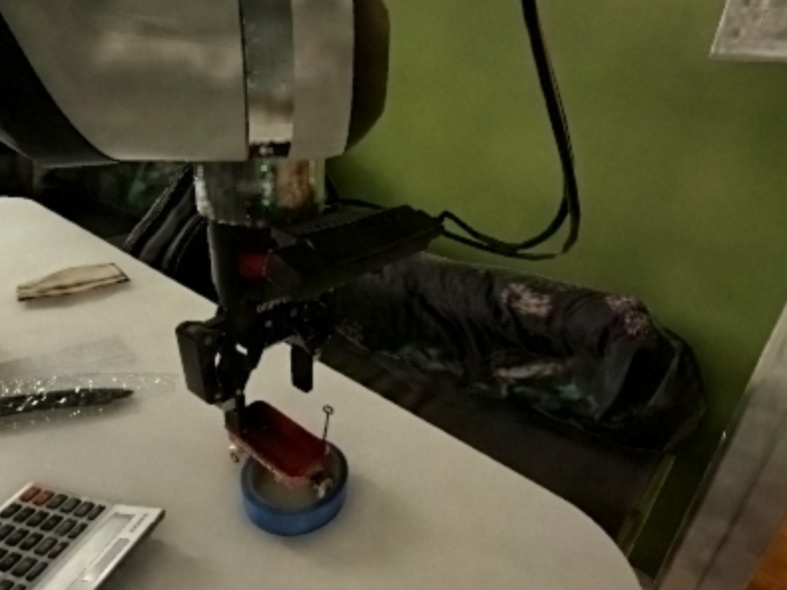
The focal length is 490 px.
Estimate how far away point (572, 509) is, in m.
0.45
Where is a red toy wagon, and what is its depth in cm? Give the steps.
Position in the image: (275, 445)
Opposite edges: (229, 446), (328, 452)
Apparent size = √((328 − 229)² + (452 − 446)²) = 99 px
Real size ≈ 9.3 cm
Depth = focal length × real size / apparent size = 490 × 9.3 / 99 = 46.0 cm
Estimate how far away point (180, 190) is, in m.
1.13
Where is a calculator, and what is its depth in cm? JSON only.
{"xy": [46, 527], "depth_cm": 38.4}
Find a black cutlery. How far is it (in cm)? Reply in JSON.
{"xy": [18, 407], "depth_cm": 50.7}
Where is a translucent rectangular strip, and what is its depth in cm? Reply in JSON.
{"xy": [30, 365], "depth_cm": 59.4}
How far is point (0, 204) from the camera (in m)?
1.16
